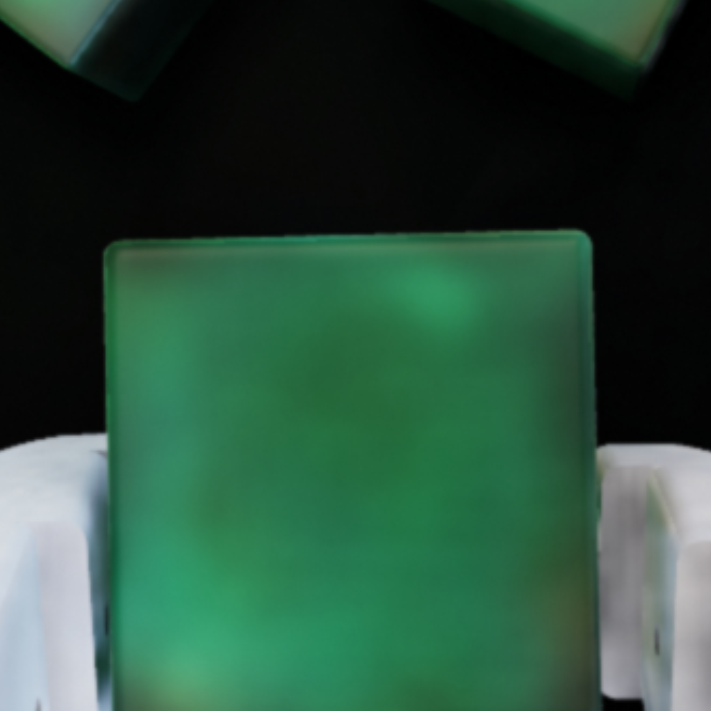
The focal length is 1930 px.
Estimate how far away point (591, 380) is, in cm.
7.9
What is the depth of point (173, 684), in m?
0.079
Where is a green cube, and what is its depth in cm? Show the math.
Location: (259, 453)
Endpoints: (108, 485), (596, 477)
Span in the image = √((596 - 108)² + (485 - 477)²) = 488 px
True span ≈ 2.0 cm
Depth = focal length × true span / span in the image = 1930 × 2.0 / 488 = 7.9 cm
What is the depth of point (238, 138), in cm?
14.9
